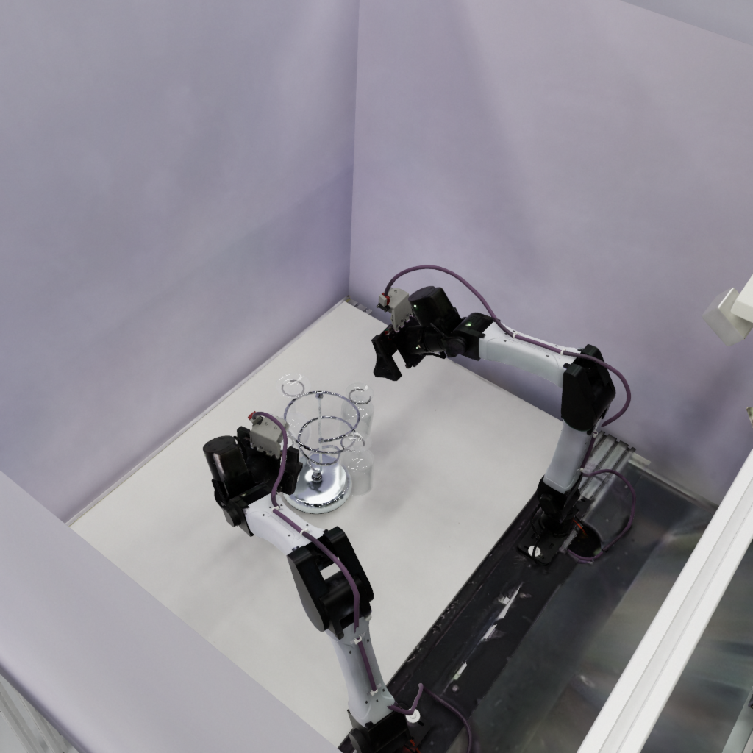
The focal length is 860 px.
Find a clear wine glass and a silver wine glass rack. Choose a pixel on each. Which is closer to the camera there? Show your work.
Clear wine glass: at (351, 470), depth: about 160.6 cm
Silver wine glass rack: at (309, 495), depth: about 180.3 cm
Comparison: 160.6 < 180.3
Closer: clear wine glass
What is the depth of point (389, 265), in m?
2.124
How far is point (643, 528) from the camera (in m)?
1.816
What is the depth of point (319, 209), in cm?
196.6
